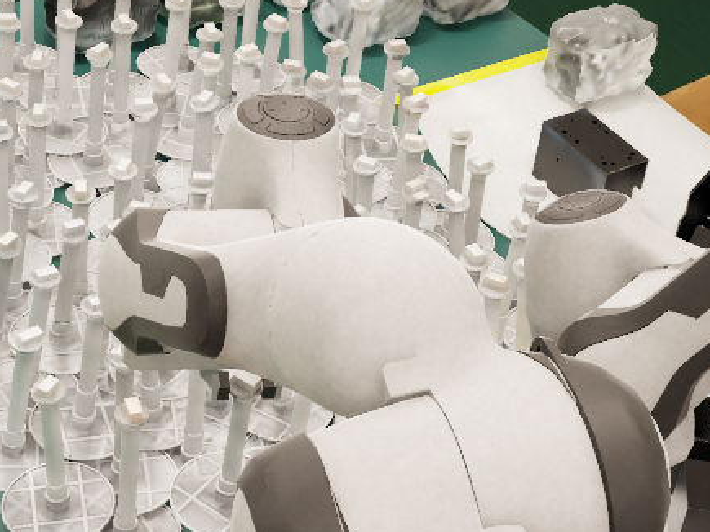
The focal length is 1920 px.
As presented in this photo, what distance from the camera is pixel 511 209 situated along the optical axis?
2.087 meters

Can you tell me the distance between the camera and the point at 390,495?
899mm

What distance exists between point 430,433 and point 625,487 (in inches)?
3.83

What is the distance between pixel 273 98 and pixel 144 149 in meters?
0.616

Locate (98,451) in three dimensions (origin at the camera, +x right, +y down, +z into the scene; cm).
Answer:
(-22.6, 16.3, 171.5)

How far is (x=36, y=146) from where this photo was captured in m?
1.901

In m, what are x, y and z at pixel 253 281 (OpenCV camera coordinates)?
(-0.057, 0.009, 1.087)

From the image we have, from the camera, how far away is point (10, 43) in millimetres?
2012

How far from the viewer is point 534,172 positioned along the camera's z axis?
2134 mm

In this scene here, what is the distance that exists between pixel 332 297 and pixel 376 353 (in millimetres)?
37

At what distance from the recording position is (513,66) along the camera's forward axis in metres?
2.315

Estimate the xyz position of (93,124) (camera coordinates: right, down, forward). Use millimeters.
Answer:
(-274, -149, 2024)

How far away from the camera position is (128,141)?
210.5 cm

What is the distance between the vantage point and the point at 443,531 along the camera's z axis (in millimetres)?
895

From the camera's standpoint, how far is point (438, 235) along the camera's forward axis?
202.0 centimetres

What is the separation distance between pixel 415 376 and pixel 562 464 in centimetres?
9.0
